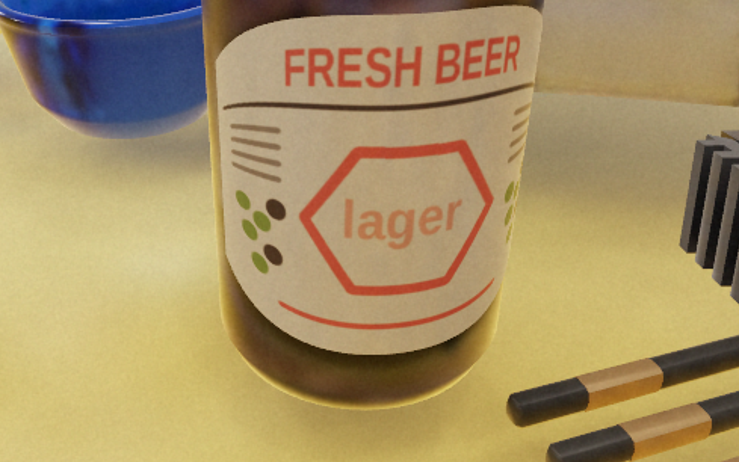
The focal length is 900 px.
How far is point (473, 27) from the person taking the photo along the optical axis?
0.548 feet

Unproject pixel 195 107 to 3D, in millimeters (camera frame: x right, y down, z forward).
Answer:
(-65, -46, 332)

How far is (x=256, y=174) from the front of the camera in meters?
0.187

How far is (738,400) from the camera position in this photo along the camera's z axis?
0.716ft

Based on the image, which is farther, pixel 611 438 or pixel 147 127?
pixel 147 127

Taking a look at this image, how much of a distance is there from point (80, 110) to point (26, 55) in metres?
0.027

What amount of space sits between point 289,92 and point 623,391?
113 mm

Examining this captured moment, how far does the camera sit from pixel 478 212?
19.3 centimetres

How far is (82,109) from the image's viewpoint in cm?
31.5

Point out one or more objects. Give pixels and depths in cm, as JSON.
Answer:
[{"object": "brown beer bottle", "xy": [389, 106], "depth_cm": 17.0}, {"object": "blue round container", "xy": [145, 64], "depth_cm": 30.5}]

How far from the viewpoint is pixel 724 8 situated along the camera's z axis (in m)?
0.295

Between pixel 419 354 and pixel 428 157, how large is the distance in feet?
0.168

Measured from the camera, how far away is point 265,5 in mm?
166

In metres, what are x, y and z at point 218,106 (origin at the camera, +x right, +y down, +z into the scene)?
(-0.032, -0.026, 0.189)

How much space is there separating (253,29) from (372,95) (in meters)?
0.026

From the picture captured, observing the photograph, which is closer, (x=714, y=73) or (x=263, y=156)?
(x=263, y=156)

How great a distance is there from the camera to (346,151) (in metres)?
0.175
